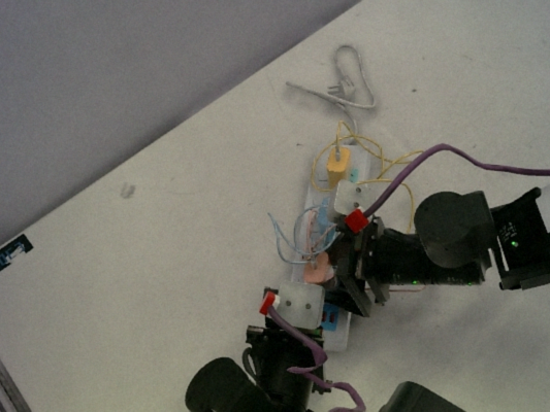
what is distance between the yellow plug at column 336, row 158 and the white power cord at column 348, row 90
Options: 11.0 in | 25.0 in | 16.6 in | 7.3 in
7.3 in

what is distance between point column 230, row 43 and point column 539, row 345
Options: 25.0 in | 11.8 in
25.0 in

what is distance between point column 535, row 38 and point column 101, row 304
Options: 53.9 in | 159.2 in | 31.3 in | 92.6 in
31.3 in

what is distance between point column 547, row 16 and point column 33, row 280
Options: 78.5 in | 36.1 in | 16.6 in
36.1 in

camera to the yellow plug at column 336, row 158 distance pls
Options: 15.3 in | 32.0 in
32.0 in

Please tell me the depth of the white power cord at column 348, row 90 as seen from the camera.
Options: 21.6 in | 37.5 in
37.5 in

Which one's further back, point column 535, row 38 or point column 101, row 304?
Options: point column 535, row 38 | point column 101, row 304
point column 535, row 38

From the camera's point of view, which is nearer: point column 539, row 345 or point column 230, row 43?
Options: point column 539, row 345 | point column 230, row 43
point column 539, row 345

